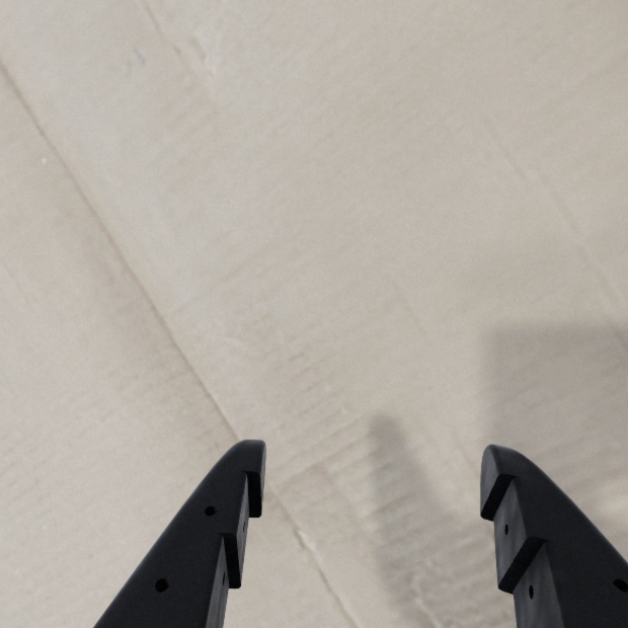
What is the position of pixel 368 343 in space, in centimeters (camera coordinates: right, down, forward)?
(1.8, 1.0, 13.6)

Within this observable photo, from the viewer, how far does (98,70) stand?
14.0cm

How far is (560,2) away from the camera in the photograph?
0.12 metres

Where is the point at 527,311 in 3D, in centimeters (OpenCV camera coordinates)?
(6.5, -0.1, 12.8)

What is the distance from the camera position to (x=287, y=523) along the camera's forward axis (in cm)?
14.6

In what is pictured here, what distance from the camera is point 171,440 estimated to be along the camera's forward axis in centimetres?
15.0

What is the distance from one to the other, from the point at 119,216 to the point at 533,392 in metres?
0.15

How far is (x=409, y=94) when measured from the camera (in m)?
0.13

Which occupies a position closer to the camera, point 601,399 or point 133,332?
point 601,399

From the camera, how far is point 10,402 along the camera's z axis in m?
0.16

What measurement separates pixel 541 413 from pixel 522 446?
0.01m

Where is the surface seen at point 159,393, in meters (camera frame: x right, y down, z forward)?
(-0.058, 0.030, 0.149)

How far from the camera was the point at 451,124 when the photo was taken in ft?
0.41

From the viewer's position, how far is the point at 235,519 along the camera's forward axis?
52mm

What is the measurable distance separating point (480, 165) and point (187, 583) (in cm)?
12.8

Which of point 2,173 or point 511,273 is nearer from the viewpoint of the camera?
point 511,273

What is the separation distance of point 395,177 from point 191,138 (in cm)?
7.0

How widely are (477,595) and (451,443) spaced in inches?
2.08

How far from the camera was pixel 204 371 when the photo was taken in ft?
0.48

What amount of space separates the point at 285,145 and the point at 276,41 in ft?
0.11
